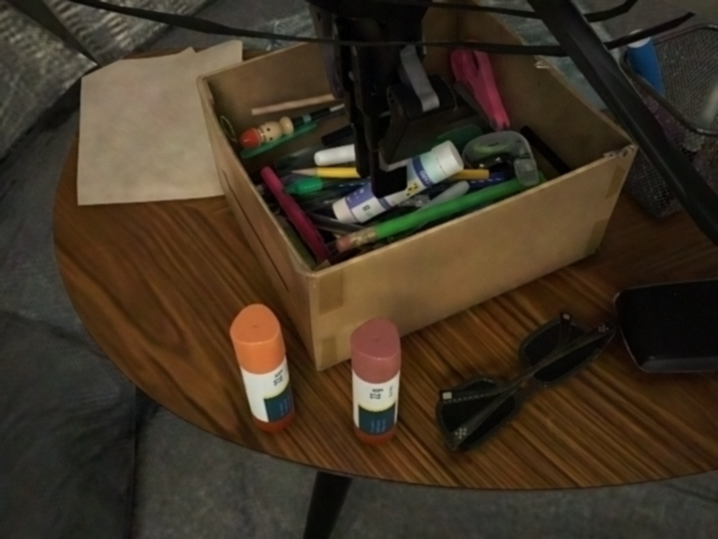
the green pencil located at (398, 225) depth estimate (inches): 19.6
depth of pixel (551, 420) (inches): 19.2
the novelty writing utensil located at (250, 138) observed depth (inches): 21.7
depth to the black sunglasses located at (569, 347) (inches): 19.2
farther item, pixel (205, 162) vs the orange capped glue located at (263, 389): pixel (205, 162)
more distant: pixel (141, 1) or pixel (675, 456): pixel (141, 1)
viewer distance to pixel (694, 269) (inches): 22.1
deeper of pixel (434, 39) and pixel (72, 398): pixel (72, 398)
